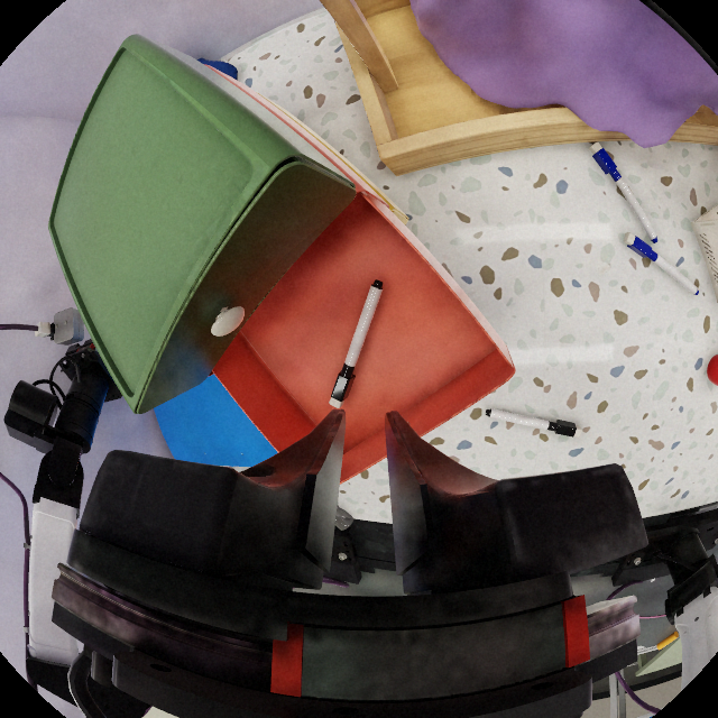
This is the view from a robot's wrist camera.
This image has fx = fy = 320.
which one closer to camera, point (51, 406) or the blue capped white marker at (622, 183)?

the blue capped white marker at (622, 183)

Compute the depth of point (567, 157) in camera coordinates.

about 21.6 cm

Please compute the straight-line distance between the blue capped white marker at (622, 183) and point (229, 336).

about 36.4 cm

